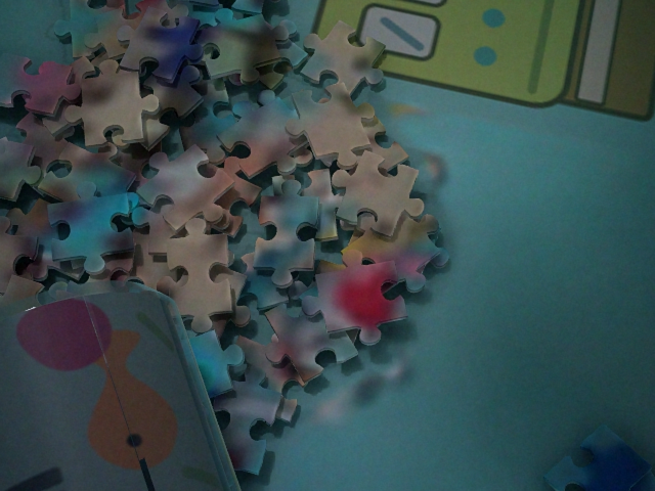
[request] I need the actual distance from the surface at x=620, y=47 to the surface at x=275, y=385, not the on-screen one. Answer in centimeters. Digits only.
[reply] 12.0
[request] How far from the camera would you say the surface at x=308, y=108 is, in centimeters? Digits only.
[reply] 26.6
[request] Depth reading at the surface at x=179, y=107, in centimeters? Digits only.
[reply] 26.8
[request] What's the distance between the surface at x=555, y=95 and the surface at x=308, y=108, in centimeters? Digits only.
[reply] 6.1
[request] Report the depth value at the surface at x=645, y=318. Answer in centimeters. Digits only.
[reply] 25.6
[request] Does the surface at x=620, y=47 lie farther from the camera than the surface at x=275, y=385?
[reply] Yes
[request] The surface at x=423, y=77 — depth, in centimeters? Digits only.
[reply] 28.0
